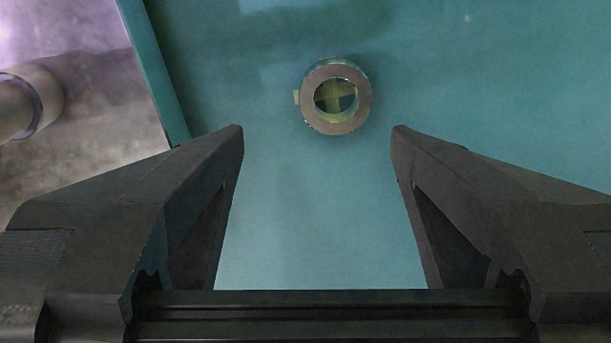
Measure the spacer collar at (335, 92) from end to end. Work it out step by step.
True size ≈ 2.6 cm
Opposite edges: (335, 57), (335, 135)
Apparent size = 135 − 57 = 78 px
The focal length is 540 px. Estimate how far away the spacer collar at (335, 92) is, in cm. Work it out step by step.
Depth = focal length × true size / apparent size = 540 × 2.6 / 78 = 18.0 cm
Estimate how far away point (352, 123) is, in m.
0.182
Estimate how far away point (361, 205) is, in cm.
20.6
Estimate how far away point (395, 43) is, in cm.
18.4
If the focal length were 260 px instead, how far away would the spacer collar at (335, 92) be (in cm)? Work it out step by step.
Depth = focal length × true size / apparent size = 260 × 2.6 / 78 = 8.7 cm
